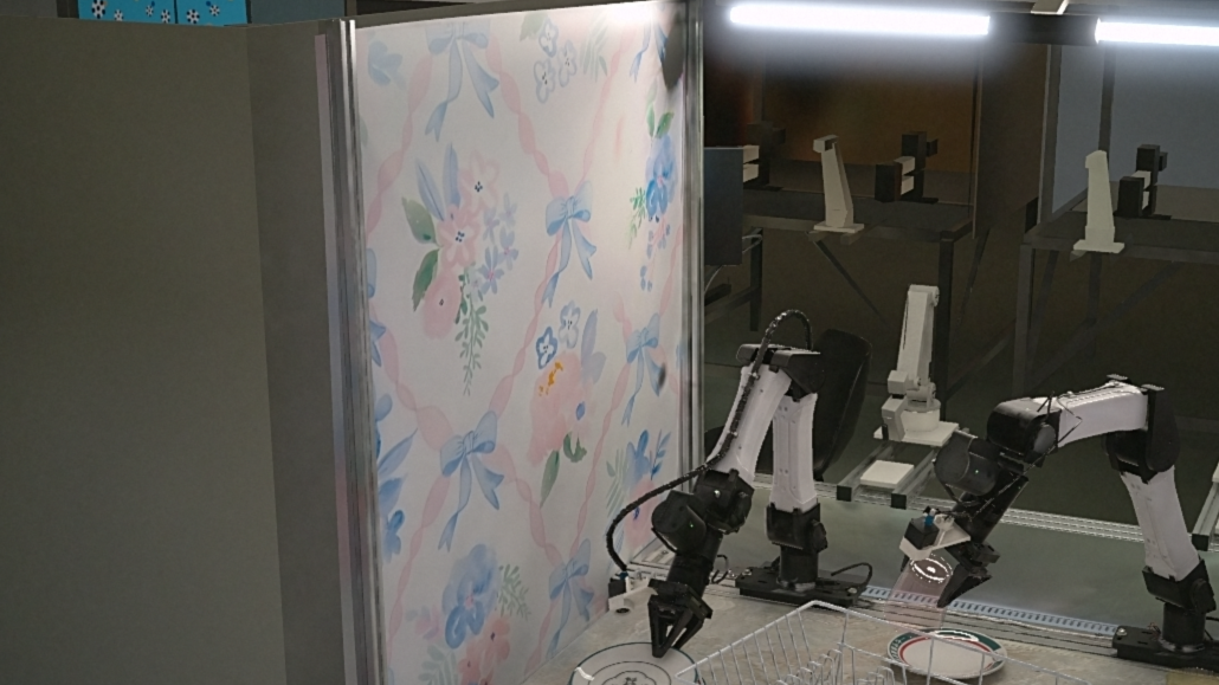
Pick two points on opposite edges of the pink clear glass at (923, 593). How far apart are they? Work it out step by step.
Actual size ≈ 11.6 cm
Endpoints: (903, 635), (941, 557)
Apparent size = sqrt((941 - 903)^2 + (635 - 557)^2) = 87 px
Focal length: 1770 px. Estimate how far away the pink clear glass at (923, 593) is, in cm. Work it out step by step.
Depth = focal length * actual size / apparent size = 1770 * 11.6 / 87 = 236.0 cm
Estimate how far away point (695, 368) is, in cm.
308.5
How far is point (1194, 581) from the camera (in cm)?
257.0
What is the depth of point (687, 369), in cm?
309.1
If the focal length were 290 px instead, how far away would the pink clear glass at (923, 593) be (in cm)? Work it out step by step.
Depth = focal length * actual size / apparent size = 290 * 11.6 / 87 = 38.7 cm
